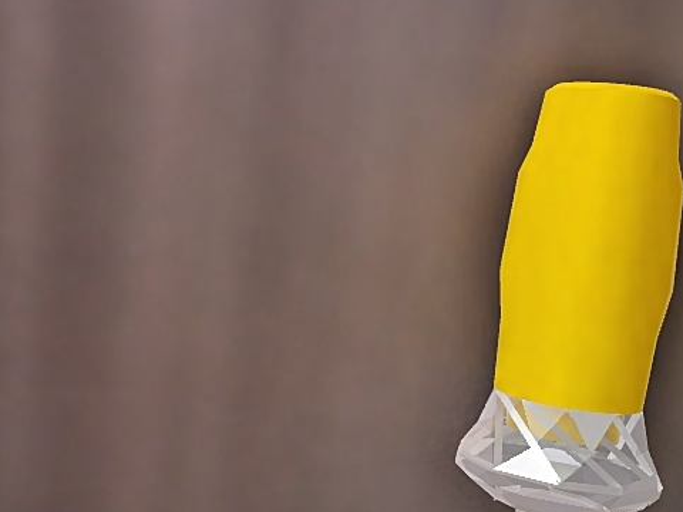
> Between the surface at <532, 184> and the surface at <559, 90>, how far is it?
12 millimeters
> From this vantage point, how far off is the surface at <594, 322>?
142 millimeters
> How much distance lies between the surface at <579, 262> and the surface at <594, 322>, point to point?
8 millimeters
> What's the depth of the surface at <621, 228> in this frame?
141 millimeters
> please estimate depth for the surface at <613, 241>
141 millimeters
> Estimate the camera's range to the surface at <532, 184>.
147 millimeters
